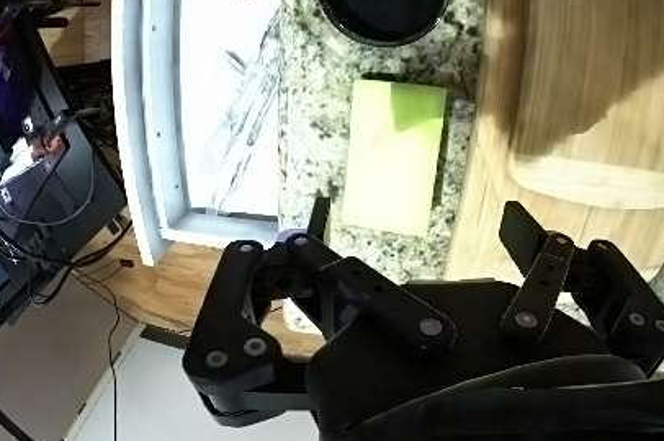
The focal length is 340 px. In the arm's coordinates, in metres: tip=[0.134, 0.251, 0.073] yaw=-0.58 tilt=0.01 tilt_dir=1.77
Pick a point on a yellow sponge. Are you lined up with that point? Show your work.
Yellow sponge: pixel (378, 185)
Going straight down, the gripper lands at: (401, 159)
Offset right in the image ≈ -0.015 m
Offset up in the image ≈ -0.022 m
Image right, in the arm's axes = (cos(yaw), sin(yaw)) = (cos(-0.58), sin(-0.58)) = (0.836, -0.548)
Image up, in the arm's axes = (-sin(yaw), cos(yaw)) = (0.548, 0.836)
Move = offset right × image right + offset up × image up = -0.015 × (0.836, -0.548) + (-0.022) × (0.548, 0.836) = (-0.025, -0.010) m
Goal = tip + move = (0.134, 0.251) + (-0.025, -0.010) = (0.109, 0.241) m
Length of the move = √((-0.025)² + (-0.010)²) = 0.027 m
Lined up (within 0.02 m)? 0.027 ≥ 0.02, so no
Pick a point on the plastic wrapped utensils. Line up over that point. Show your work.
Plastic wrapped utensils: pixel (249, 115)
Going straight down, the gripper lands at: (401, 159)
Offset right in the image ≈ -0.160 m
Offset up in the image ≈ 0.005 m
Image right, in the arm's axes = (cos(yaw), sin(yaw)) = (cos(-0.58), sin(-0.58)) = (0.836, -0.548)
Image up, in the arm's axes = (-sin(yaw), cos(yaw)) = (0.548, 0.836)
Move = offset right × image right + offset up × image up = -0.160 × (0.836, -0.548) + 0.005 × (0.548, 0.836) = (-0.131, 0.092) m
Goal = tip + move = (0.134, 0.251) + (-0.131, 0.092) = (0.003, 0.343) m
Length of the move = √((-0.131)² + 0.092²) = 0.160 m
Lined up already (within 0.02 m)? 0.160 ≥ 0.02, so no
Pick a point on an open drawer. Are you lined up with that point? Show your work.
Open drawer: pixel (167, 44)
Going straight down, the gripper lands at: (401, 159)
Offset right in the image ≈ -0.270 m
Offset up in the image ≈ 0.097 m
Image right, in the arm's axes = (cos(yaw), sin(yaw)) = (cos(-0.58), sin(-0.58)) = (0.836, -0.548)
Image up, in the arm's axes = (-sin(yaw), cos(yaw)) = (0.548, 0.836)
Move = offset right × image right + offset up × image up = -0.270 × (0.836, -0.548) + 0.097 × (0.548, 0.836) = (-0.173, 0.229) m
Goal = tip + move = (0.134, 0.251) + (-0.173, 0.229) = (-0.039, 0.480) m
Length of the move = √((-0.173)² + 0.229²) = 0.287 m
Lined up (within 0.02 m)? 0.287 ≥ 0.02, so no
